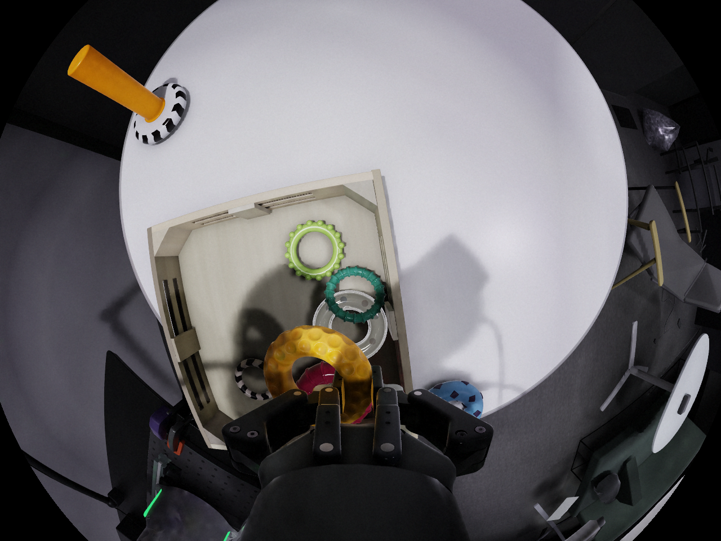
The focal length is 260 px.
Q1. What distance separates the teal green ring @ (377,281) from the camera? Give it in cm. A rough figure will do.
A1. 28

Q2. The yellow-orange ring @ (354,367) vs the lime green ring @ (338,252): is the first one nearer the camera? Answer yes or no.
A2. yes

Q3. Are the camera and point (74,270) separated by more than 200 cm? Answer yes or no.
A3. no

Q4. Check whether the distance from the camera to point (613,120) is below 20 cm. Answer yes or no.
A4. no

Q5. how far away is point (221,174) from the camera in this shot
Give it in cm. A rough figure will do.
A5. 29

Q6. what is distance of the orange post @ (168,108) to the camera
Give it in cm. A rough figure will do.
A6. 26

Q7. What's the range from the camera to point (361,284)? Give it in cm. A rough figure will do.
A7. 30

